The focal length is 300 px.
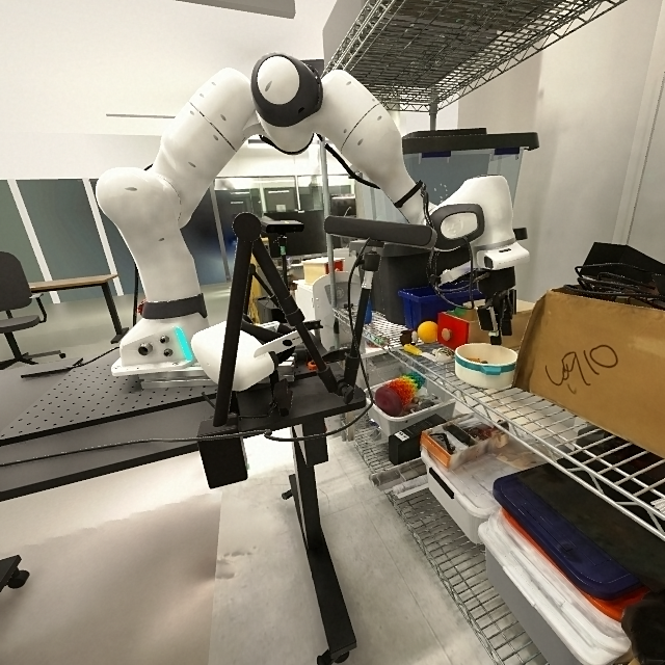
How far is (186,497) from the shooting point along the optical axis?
135.2 centimetres

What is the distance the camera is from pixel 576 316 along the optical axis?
0.507m

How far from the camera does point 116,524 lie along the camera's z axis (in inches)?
49.09

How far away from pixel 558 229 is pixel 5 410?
2.002 metres

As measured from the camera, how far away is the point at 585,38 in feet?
3.870

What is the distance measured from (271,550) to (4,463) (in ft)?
2.961

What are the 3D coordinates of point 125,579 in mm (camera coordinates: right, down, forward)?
(-710, 846, 1039)

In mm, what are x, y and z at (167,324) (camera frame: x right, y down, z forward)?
(-348, -16, 640)

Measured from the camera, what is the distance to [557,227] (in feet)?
4.600

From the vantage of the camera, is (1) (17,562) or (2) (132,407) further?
(1) (17,562)

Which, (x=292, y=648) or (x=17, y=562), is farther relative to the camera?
(x=17, y=562)

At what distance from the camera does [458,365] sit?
0.675 m

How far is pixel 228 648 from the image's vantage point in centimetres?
84.3

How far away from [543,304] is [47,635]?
160.0 cm

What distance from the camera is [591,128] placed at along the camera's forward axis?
1.215 metres

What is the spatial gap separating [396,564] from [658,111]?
1.780m

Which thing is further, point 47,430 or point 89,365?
point 89,365
